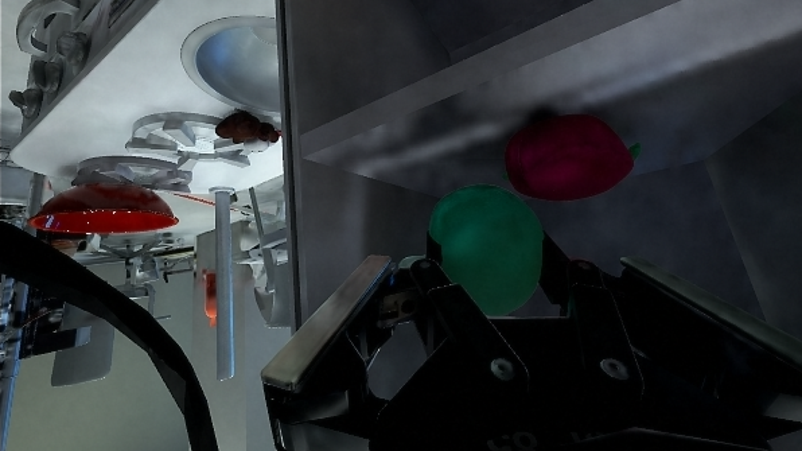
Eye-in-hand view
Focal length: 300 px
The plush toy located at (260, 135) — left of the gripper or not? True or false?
True.
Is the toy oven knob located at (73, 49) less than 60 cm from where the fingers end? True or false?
True.
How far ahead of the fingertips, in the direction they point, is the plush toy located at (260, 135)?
The plush toy located at (260, 135) is 226 mm ahead.
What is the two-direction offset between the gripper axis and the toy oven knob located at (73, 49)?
To center the toy oven knob located at (73, 49) on the tool axis, the gripper moves 386 mm left and 128 mm up.
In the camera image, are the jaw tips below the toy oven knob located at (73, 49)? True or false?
True.
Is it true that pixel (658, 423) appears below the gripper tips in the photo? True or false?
True.
